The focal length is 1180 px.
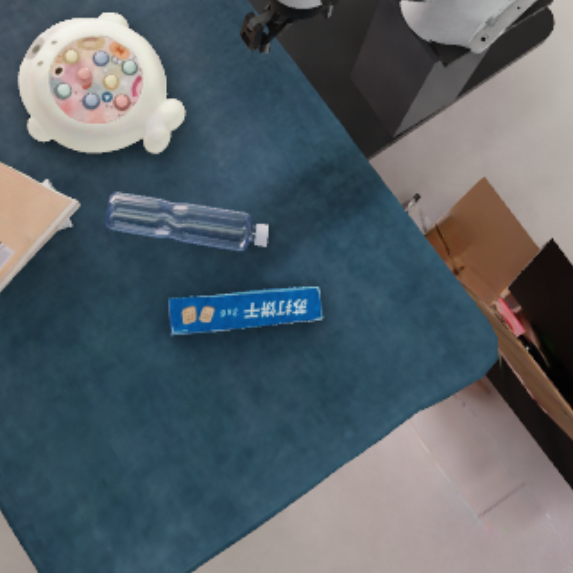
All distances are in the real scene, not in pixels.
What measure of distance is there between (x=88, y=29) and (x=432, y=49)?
0.527m

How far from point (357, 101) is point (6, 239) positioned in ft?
3.241

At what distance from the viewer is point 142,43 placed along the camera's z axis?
5.653 ft

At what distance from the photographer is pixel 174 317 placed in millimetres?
1653

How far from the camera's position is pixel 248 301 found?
166.6 cm

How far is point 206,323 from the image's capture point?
165.5 centimetres

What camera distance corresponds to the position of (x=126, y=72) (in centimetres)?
170.6

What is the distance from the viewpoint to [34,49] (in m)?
1.721

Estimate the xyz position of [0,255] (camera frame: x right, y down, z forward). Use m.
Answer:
(-0.388, -0.042, 1.593)

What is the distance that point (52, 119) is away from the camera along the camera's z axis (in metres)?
1.686

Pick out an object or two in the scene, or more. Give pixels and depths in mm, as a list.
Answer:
- blue cookie box (255, 305): 1666 mm
- clear plastic bottle (133, 213): 1663 mm

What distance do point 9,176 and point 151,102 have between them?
231 millimetres

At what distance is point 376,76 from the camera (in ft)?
6.743

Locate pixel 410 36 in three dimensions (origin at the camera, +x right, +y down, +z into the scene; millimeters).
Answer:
(194, -389, 1831)
